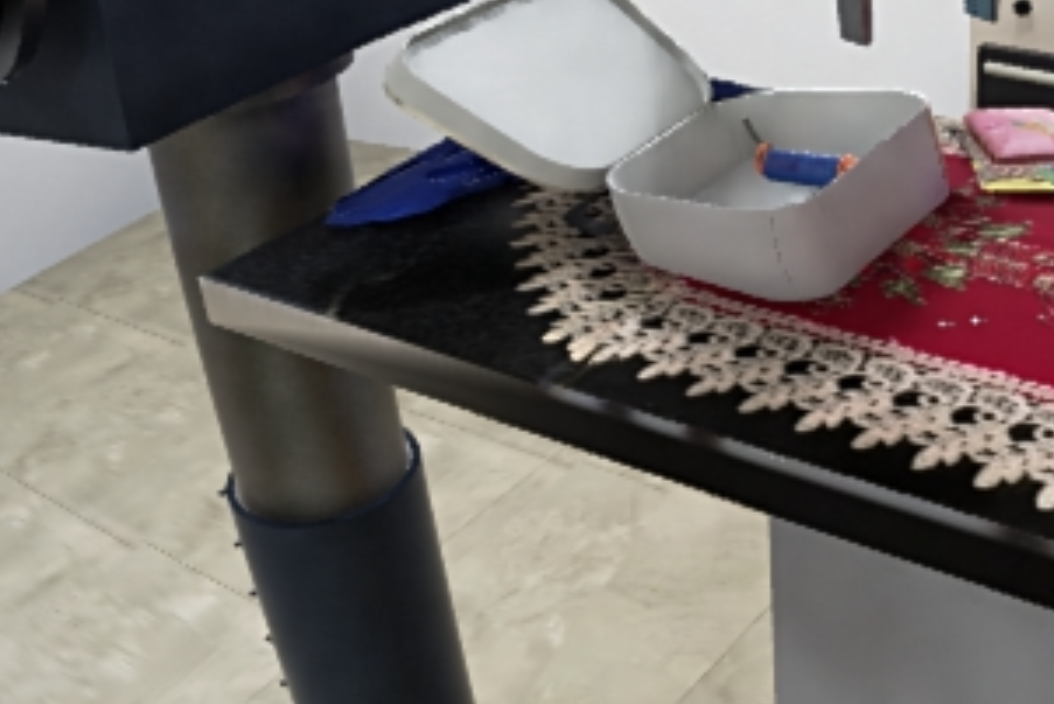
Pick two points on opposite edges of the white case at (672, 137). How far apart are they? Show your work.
Physical span ≈ 29.5 cm
Edge pixels: (406, 38), (912, 227)
Span in pixels = √((912 - 406)² + (227 - 38)²) = 540 px
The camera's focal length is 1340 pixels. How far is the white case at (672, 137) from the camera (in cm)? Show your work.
Distance from the camera = focal length · physical span / span in pixels = 1340 · 29.5 / 540 = 73.2 cm
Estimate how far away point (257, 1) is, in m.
0.727
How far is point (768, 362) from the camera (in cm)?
59.9
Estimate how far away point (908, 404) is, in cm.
56.4
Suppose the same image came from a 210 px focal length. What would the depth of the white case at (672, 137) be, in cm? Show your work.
Distance from the camera = focal length · physical span / span in pixels = 210 · 29.5 / 540 = 11.5 cm
